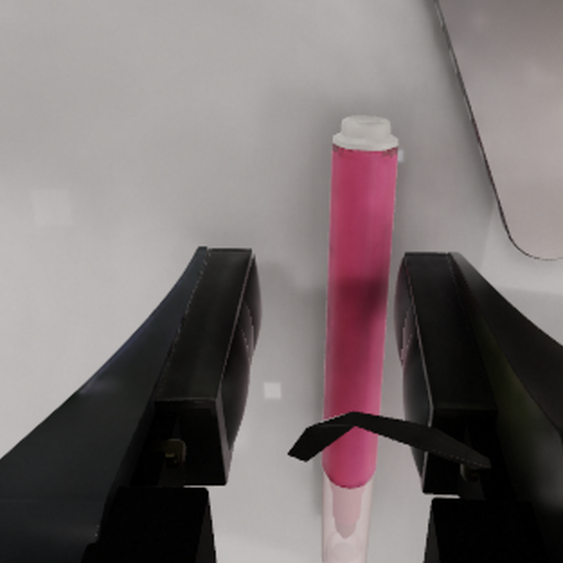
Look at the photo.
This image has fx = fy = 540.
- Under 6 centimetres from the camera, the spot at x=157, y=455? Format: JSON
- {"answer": false}
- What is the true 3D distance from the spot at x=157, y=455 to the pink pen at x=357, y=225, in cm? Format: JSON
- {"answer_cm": 6.1}
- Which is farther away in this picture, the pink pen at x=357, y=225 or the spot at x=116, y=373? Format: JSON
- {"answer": "pink pen at x=357, y=225"}
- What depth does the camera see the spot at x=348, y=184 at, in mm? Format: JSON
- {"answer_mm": 115}
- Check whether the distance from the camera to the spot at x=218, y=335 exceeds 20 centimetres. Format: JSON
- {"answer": false}
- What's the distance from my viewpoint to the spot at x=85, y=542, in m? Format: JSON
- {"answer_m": 0.071}
